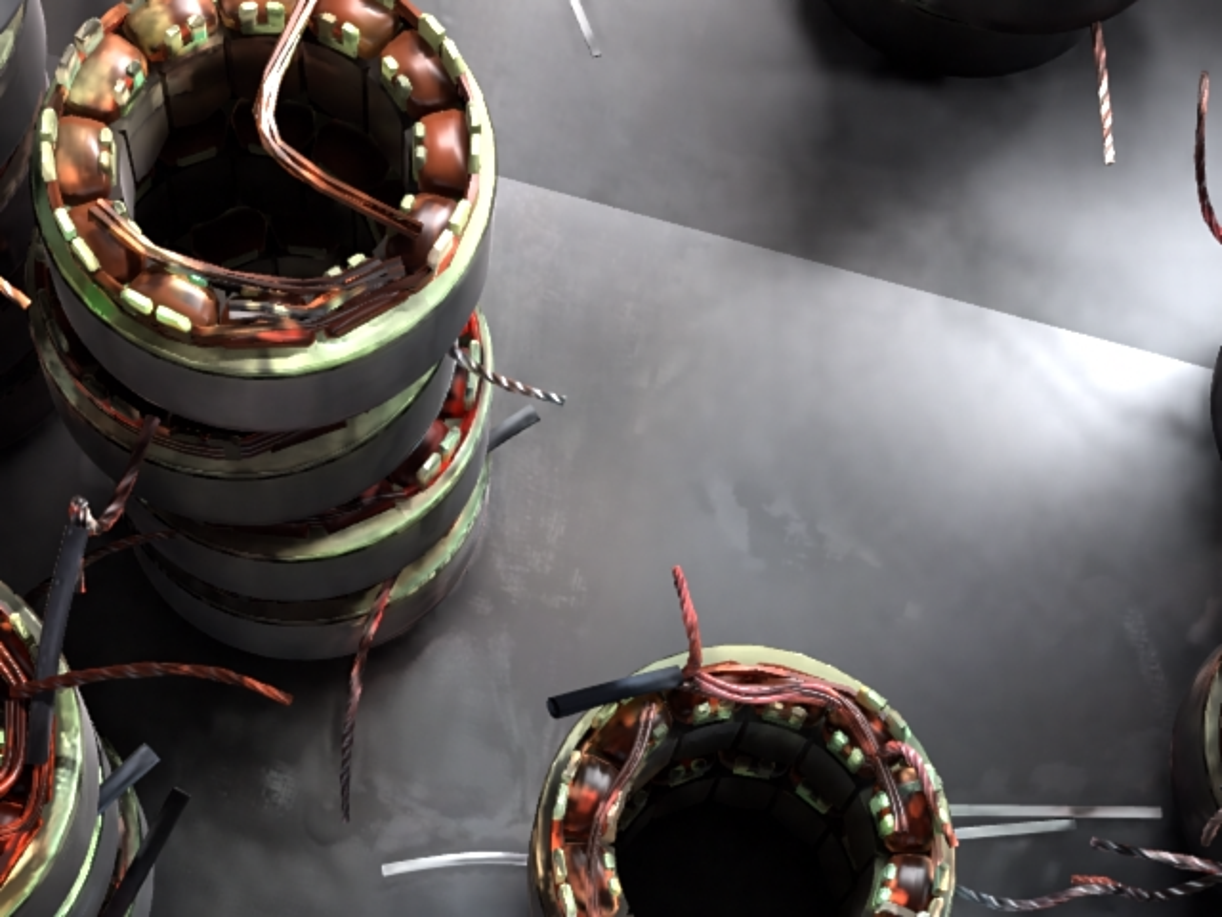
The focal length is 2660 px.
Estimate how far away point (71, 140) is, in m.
0.68
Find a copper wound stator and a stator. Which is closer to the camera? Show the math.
Copper wound stator: pixel (896, 853), depth: about 75.6 cm
Stator: pixel (380, 316), depth: about 67.4 cm
Comparison: 67.4 < 75.6
Closer: stator
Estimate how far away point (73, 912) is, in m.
0.74
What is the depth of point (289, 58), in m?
0.69
